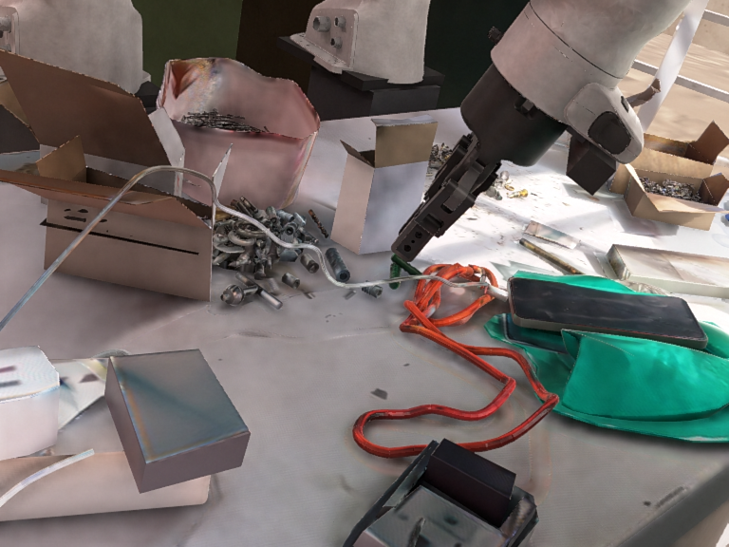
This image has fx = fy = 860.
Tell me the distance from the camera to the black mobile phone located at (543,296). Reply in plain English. The camera is separated from the black mobile phone located at (543,296) by 71.5 cm.
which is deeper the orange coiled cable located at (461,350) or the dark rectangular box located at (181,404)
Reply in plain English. Ranking the orange coiled cable located at (461,350) and the dark rectangular box located at (181,404) by depth, the farther comes out as the orange coiled cable.
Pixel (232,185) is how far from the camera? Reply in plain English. Pixel (232,185) appears at a camera distance of 77.4 cm.
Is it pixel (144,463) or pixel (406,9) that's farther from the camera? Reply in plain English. Of pixel (144,463) and pixel (406,9), the more remote from the camera is pixel (406,9).
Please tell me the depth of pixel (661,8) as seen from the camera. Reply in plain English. From where the picture was taken, pixel (661,8) is about 56.6 cm away.
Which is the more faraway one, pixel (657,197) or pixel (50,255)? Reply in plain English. For pixel (657,197) versus pixel (50,255), the deeper object is pixel (657,197).
